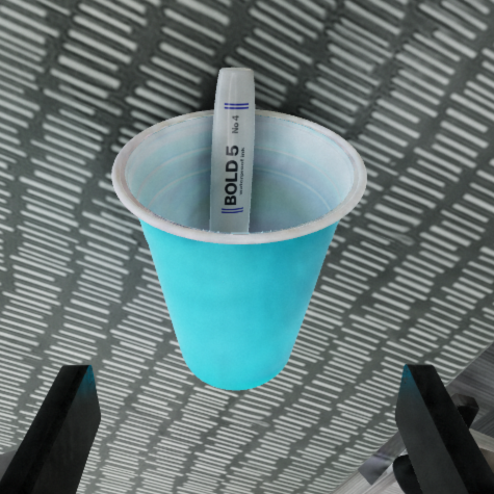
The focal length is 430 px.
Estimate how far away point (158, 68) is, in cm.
19.8
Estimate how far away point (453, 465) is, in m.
0.089
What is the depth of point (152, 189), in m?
0.193
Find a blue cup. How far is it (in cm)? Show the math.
Location: (221, 301)
Edge pixels: (158, 275), (364, 190)
Size in pixels = √((364 − 158)² + (275 − 190)²) = 223 px
Physical size ≈ 8.6 cm
Distance from the camera = focal length × physical size / size in pixels = 430 × 8.6 / 223 = 16.6 cm
